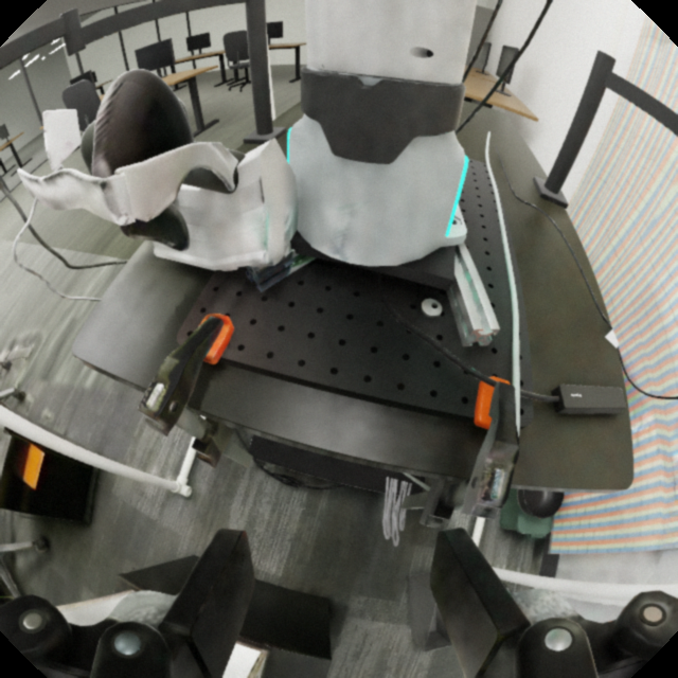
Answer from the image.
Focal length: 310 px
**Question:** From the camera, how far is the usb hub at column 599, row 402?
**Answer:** 0.21 metres.

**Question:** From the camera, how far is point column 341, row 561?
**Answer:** 0.85 metres.

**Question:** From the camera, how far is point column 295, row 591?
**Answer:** 0.77 metres.

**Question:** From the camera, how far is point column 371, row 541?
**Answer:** 0.89 metres.

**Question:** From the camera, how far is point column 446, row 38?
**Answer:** 0.11 metres.

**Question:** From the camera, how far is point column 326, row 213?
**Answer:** 0.22 metres.

